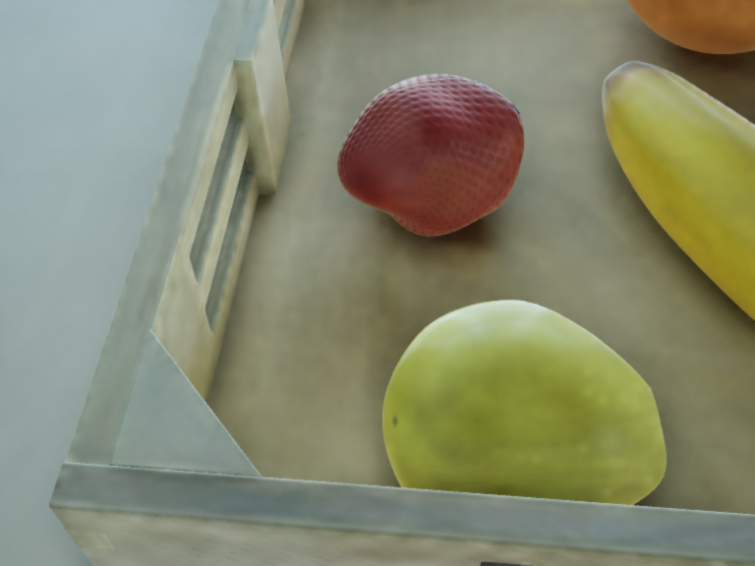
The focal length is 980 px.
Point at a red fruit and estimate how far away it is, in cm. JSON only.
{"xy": [472, 158], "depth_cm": 24.4}
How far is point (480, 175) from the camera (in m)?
0.25
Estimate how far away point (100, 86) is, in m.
0.33
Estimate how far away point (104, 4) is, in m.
0.35
